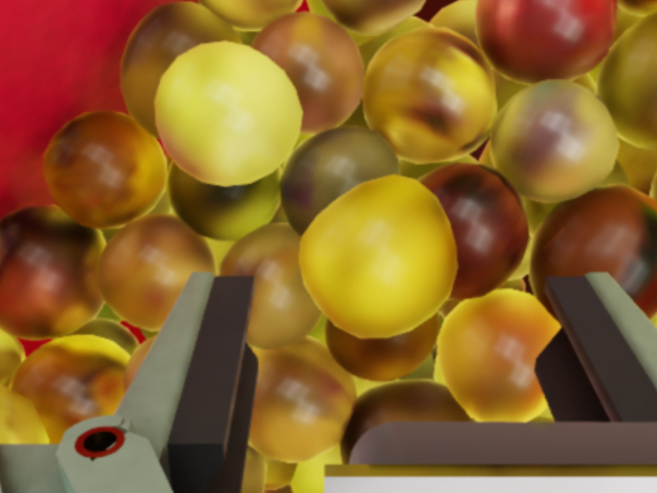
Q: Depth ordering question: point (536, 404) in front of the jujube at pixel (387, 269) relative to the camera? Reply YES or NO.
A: NO
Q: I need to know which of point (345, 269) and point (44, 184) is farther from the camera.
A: point (44, 184)
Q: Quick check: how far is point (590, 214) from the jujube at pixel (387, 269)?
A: 6.1 centimetres
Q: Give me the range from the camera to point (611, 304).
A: 14.2 centimetres
